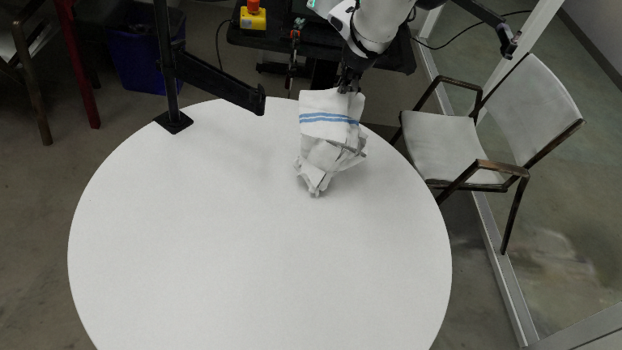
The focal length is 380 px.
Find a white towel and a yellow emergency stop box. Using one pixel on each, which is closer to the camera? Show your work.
White towel: pixel (326, 132), depth ~ 91.1 cm
Yellow emergency stop box: pixel (257, 20), depth ~ 112.8 cm
Depths: 91.1 < 112.8
Closer to the camera: white towel
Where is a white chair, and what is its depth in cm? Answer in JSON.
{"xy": [543, 115], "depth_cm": 145.4}
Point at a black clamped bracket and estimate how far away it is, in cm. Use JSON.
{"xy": [203, 79], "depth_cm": 91.2}
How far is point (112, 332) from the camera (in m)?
0.71
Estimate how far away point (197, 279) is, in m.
0.80
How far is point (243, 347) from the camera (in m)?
0.73
